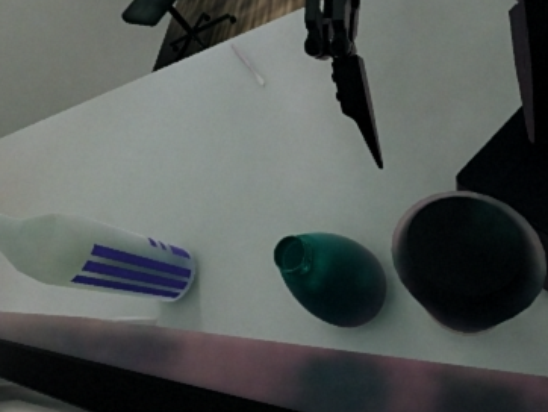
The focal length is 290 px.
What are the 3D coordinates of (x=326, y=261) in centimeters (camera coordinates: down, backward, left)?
(3.7, -21.4, -3.9)

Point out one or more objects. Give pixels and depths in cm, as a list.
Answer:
- teal bottle (345, 273): 22.7 cm
- white pump bottle (127, 264): 33.9 cm
- divider panel (208, 397): 7.7 cm
- dark bottle (488, 280): 9.8 cm

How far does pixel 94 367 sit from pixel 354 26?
182mm

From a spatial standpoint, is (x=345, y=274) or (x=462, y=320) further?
(x=345, y=274)

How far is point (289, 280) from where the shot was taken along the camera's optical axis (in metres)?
0.22

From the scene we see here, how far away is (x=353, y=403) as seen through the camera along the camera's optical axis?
7.8cm

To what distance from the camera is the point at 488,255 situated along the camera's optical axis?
100 mm

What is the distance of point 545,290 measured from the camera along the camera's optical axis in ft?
0.77

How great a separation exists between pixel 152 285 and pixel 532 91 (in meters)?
0.39

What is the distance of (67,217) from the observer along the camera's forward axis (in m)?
0.30

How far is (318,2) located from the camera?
0.13 meters

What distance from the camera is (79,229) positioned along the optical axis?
0.30 m

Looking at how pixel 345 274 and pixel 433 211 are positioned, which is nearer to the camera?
pixel 433 211

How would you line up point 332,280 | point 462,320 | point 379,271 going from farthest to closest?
point 379,271, point 332,280, point 462,320

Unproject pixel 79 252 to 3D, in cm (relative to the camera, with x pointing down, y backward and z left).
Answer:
(4.0, -29.6, 18.3)

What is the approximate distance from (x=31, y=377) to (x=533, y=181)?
36.5cm

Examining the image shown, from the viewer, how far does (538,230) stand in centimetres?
16.6

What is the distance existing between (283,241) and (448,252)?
12.4 centimetres
